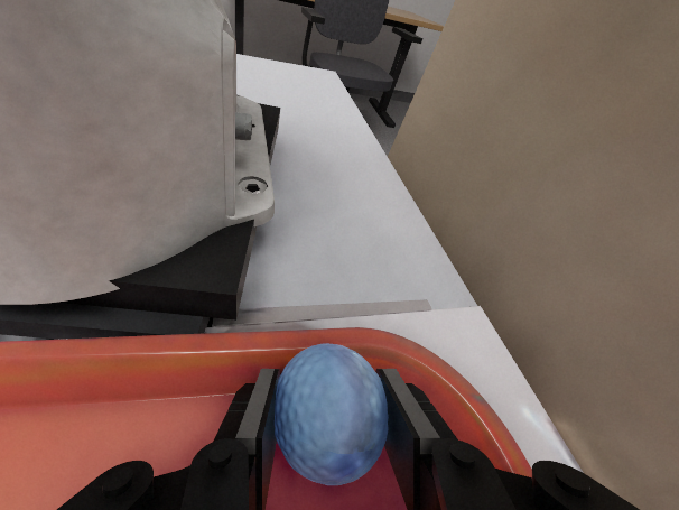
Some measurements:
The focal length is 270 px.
Input: Can you tell how far the blue ball at [349, 400] is from the camera, in meters? Digits only.
Output: 0.085
Input: At what distance from the camera does the spot at pixel [322, 434] appear, in meters? Digits only.
Output: 0.082
Input: Which object has the greater depth, the spot at pixel [176, 279] or the spot at pixel [244, 297]?
Output: spot at pixel [244, 297]
Input: which of the spot at pixel [385, 365] and the spot at pixel [417, 223] does the camera see from farther away
Output: spot at pixel [417, 223]
